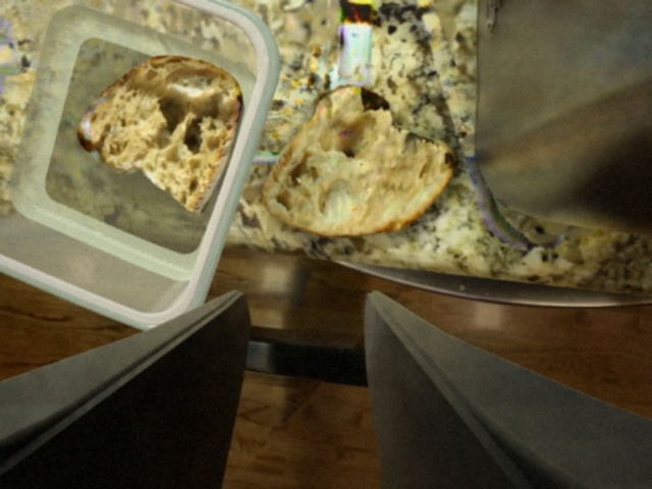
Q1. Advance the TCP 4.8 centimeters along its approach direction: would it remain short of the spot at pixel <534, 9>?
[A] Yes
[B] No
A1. [A]

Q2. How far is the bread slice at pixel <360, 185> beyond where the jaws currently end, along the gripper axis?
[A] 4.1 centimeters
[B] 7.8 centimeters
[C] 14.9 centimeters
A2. [C]

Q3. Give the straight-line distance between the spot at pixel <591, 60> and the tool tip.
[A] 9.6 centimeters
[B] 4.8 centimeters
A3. [A]

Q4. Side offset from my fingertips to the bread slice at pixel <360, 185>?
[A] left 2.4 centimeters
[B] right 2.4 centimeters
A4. [B]

